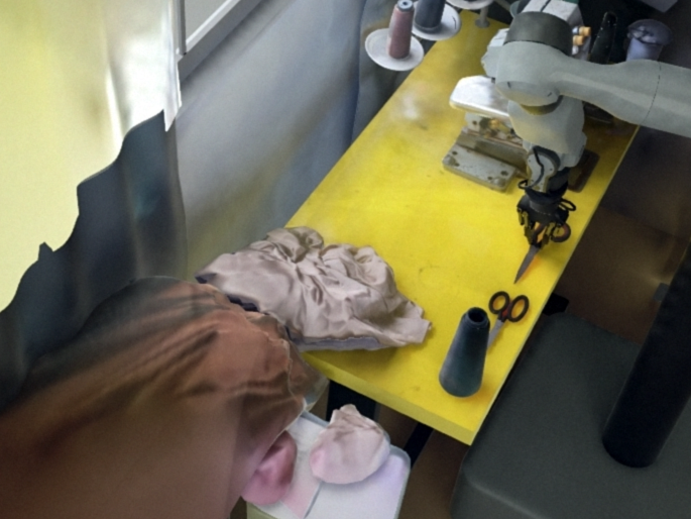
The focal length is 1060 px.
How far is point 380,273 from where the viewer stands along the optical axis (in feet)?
6.198

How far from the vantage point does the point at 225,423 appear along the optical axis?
1.591 m

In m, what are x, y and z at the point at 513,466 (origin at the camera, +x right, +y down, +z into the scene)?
(0.360, 0.443, 2.275)

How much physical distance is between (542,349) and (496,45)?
0.799m

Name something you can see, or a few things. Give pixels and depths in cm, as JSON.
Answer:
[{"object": "dusty red thread spool", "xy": [404, 11], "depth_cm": 211.8}, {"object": "dark thread cone", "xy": [465, 359], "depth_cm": 172.1}, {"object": "small pink fabric scrap", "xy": [364, 439], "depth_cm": 167.8}]

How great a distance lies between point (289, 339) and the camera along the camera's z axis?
1749mm

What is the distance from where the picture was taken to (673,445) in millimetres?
2343

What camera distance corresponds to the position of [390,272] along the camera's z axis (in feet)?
6.251

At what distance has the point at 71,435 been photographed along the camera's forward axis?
1549mm

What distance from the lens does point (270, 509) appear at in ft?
5.314

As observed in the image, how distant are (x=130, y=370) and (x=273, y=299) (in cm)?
27.1

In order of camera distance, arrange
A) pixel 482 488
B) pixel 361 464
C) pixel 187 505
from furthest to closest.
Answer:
pixel 482 488 > pixel 361 464 > pixel 187 505

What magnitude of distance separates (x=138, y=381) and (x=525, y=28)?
0.759 metres

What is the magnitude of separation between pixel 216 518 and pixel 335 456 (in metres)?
0.209

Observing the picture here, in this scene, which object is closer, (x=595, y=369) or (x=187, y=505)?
(x=187, y=505)

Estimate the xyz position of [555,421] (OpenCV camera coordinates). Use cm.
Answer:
(46.6, 35.9, 236.3)

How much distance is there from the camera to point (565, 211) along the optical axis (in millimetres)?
1914

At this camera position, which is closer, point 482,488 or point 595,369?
point 482,488
